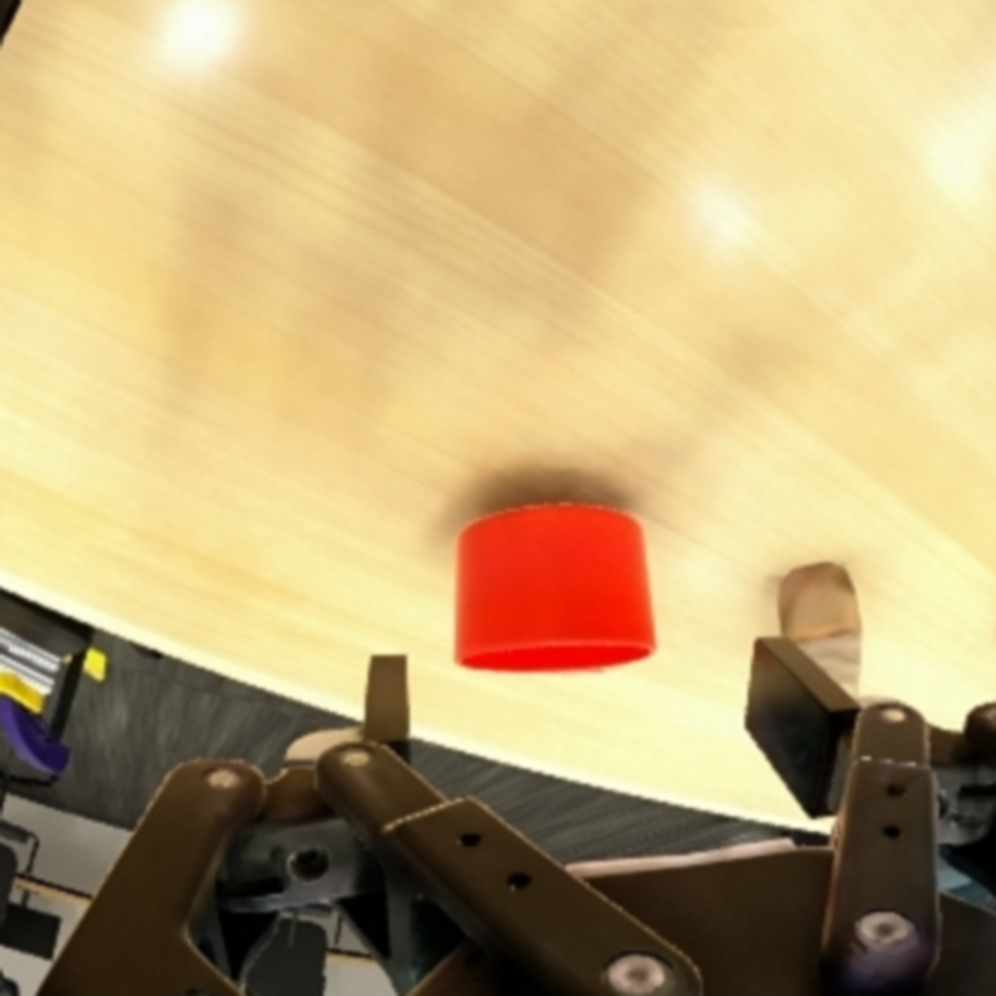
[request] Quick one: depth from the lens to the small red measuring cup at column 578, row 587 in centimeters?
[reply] 18.9 cm
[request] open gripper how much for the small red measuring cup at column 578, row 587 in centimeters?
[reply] 4.9 cm
